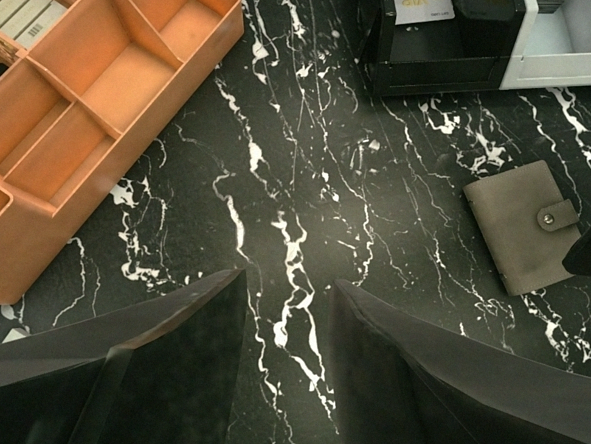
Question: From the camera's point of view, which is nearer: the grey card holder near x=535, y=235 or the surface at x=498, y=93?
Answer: The grey card holder near x=535, y=235

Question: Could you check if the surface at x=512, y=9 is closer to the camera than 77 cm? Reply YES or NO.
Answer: YES

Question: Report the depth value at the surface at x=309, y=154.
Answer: 36.0 cm

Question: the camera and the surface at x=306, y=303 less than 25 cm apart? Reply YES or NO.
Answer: NO

